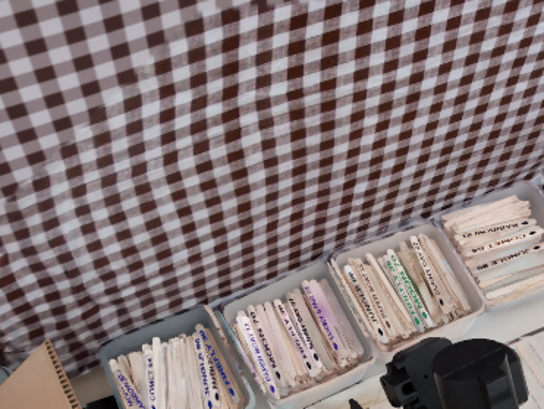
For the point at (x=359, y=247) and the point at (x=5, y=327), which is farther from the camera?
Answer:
point at (x=359, y=247)
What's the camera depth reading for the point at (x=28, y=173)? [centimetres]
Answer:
81
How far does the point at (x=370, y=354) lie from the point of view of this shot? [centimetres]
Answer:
113
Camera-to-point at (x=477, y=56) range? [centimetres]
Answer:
96
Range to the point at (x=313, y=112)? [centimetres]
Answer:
93
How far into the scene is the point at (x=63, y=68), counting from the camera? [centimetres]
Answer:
74
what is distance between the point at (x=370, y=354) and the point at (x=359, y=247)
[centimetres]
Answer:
16
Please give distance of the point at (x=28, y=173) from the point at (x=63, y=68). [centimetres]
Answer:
12
